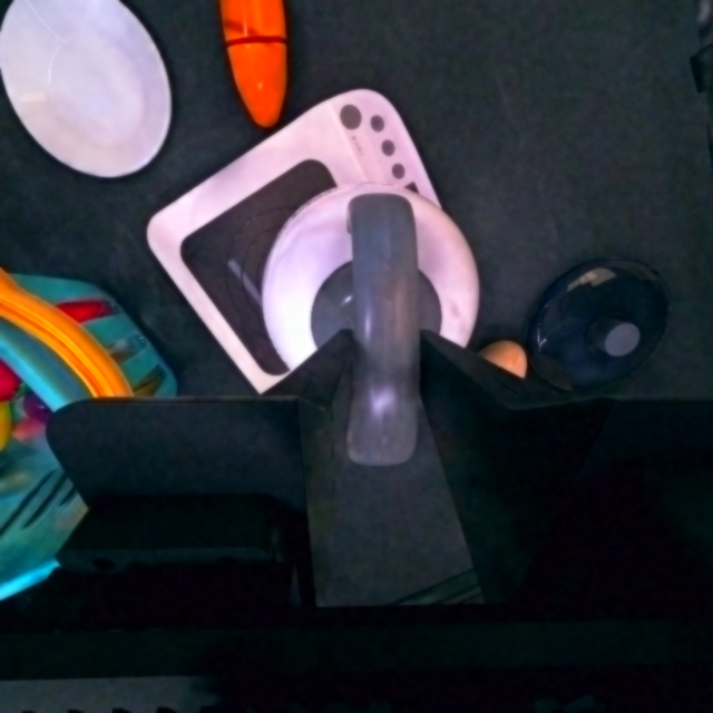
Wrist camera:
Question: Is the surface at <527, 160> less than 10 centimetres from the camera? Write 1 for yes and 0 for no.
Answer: 0

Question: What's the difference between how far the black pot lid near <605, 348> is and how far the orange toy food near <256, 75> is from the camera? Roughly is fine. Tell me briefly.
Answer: by 6 centimetres

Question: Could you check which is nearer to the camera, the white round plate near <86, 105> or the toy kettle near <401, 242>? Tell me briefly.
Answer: Going with the toy kettle.

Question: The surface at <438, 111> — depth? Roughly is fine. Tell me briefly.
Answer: Around 23 centimetres.

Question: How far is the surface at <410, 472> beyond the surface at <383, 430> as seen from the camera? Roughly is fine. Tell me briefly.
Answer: Approximately 23 centimetres.

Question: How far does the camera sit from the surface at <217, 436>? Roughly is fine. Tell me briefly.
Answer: About 4 centimetres from the camera.

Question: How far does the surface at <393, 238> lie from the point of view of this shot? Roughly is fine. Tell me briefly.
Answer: Close to 10 centimetres.

